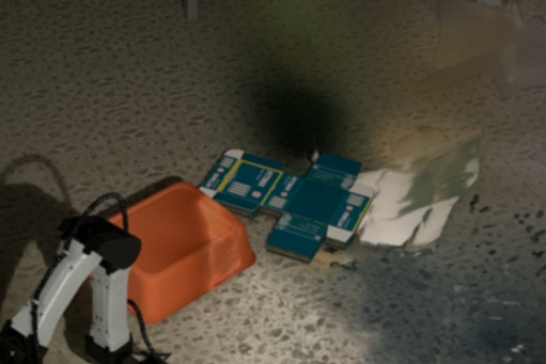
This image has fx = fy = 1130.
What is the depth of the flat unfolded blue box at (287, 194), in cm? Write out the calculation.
Physical span ≈ 37.7 cm
Opposite edges: (211, 171), (362, 217)
Apparent span = sqrt((362 - 211)^2 + (217 - 171)^2) = 158 px
Depth = focal length * physical span / apparent span = 1130 * 37.7 / 158 = 269.6 cm
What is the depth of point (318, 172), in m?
2.69
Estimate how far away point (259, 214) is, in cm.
261.4
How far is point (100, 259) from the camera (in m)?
1.91
